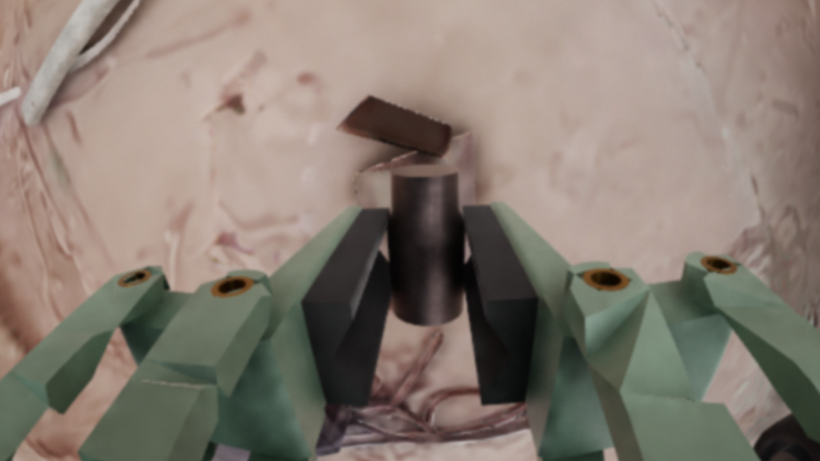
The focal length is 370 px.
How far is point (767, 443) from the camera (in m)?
0.229
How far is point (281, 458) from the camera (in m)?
0.044
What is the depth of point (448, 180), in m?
0.083
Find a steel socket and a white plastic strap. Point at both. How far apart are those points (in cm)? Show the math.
Steel socket: at (413, 267), depth ≈ 8.5 cm
White plastic strap: at (77, 61), depth ≈ 15.9 cm
Offset in the image plane ≈ 28.1 cm
Depth offset = 15.9 - 8.5 = 7.4 cm
Distance = sqrt(offset in the image plane^2 + depth offset^2) = sqrt(28.1^2 + 7.4^2) = 29.1 cm
